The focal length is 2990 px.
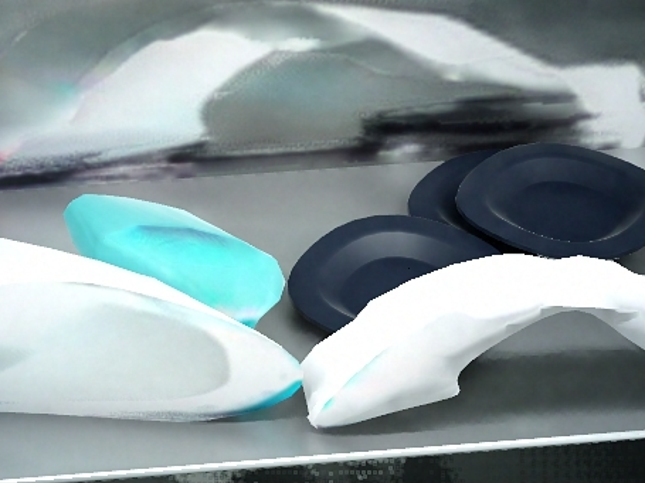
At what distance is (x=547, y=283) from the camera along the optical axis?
77.1 cm

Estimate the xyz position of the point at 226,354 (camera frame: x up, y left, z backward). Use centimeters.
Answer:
(-2.9, 2.5, -77.7)

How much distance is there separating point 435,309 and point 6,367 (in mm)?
114

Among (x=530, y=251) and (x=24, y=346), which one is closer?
(x=24, y=346)

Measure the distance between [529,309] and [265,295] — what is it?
3.11 inches

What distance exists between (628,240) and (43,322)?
0.178 meters

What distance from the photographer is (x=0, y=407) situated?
0.790 metres

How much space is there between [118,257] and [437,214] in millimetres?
114

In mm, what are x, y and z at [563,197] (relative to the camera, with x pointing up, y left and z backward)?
(13, -71, -882)

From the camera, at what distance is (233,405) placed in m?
0.785

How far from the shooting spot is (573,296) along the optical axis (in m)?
0.772

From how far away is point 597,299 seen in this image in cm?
77.3

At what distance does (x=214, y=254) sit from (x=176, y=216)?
0.072ft

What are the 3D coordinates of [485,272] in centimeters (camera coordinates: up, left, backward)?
(-0.8, -4.3, -78.1)

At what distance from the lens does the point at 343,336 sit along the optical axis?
2.605 ft

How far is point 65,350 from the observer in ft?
2.555

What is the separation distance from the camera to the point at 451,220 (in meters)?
0.879

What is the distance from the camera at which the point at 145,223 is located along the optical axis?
31.85 inches

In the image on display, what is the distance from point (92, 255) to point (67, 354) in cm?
3.9

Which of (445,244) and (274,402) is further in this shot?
(445,244)

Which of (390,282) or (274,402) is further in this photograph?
(390,282)
